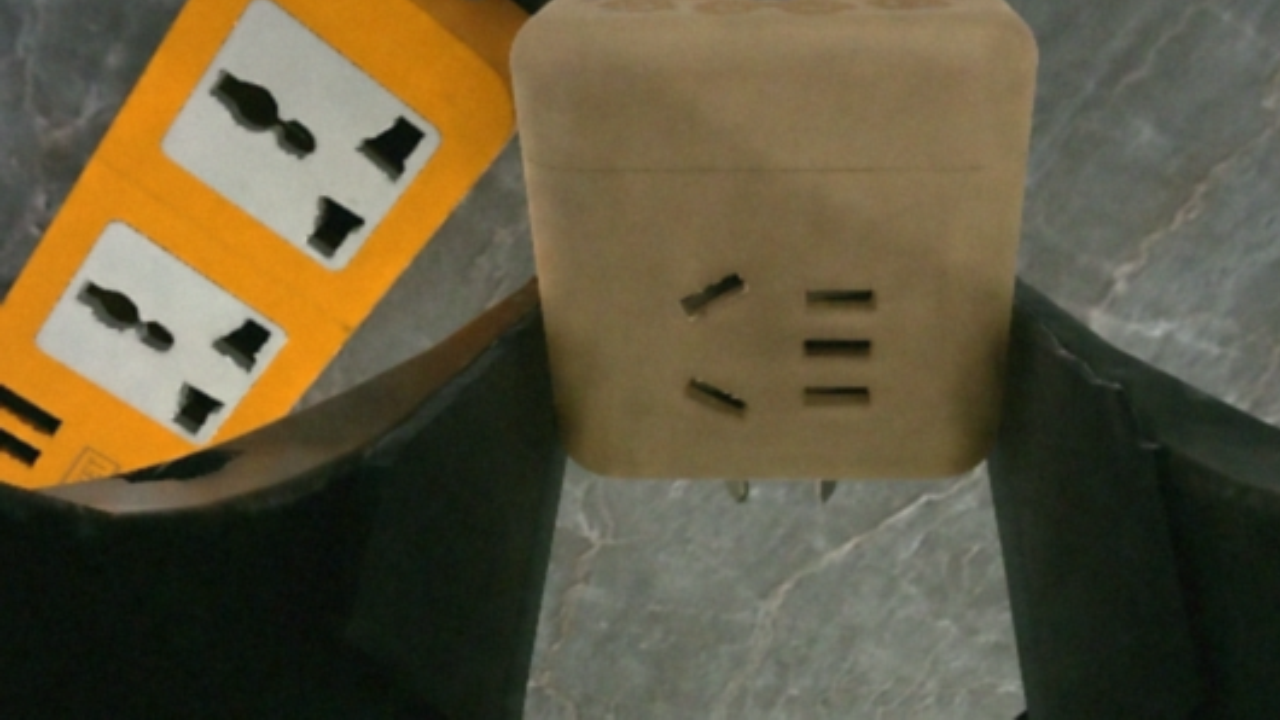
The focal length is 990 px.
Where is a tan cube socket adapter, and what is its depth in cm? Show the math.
Position in the image: (865, 141)
Edges: (529, 213), (1021, 226)
Apparent size = √((1021 − 529)² + (226 − 213)²) = 492 px
True size ≈ 5.4 cm
Depth = focal length × true size / apparent size = 990 × 5.4 / 492 = 10.9 cm
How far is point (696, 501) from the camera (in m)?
0.228
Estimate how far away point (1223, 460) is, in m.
0.075
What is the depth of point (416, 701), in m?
0.090
